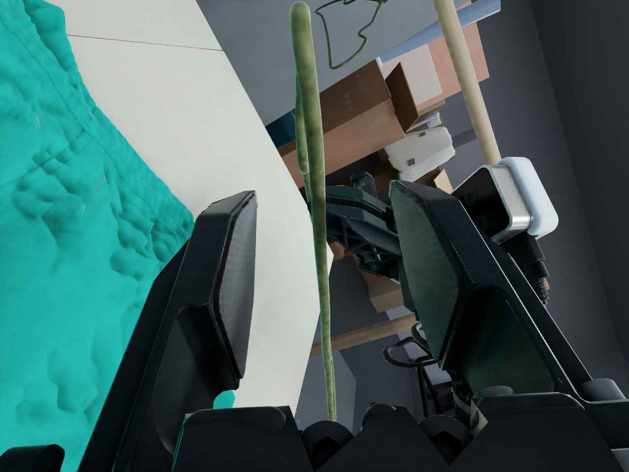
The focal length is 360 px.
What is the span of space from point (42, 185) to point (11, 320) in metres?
0.080

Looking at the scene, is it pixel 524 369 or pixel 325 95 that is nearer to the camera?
pixel 524 369

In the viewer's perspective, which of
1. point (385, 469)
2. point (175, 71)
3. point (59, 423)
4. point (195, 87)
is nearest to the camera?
point (385, 469)

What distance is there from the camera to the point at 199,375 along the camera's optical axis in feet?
0.219

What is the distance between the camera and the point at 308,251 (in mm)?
569

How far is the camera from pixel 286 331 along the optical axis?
0.416 meters

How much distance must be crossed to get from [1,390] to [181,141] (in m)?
0.263

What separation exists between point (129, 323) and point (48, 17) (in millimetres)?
212

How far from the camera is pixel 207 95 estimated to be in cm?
45.2

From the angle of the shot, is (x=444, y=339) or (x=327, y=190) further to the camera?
(x=327, y=190)

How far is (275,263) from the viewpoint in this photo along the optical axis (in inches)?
17.87

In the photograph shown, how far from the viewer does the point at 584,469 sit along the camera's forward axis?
0.026 m

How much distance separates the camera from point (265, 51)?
3.187 ft

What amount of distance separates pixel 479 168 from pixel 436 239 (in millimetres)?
161

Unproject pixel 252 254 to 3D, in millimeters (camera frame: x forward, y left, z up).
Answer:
(96, 17, -5)

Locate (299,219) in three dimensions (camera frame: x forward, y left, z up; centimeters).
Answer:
(58.6, 2.5, 2.7)

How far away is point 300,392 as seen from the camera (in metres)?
1.901
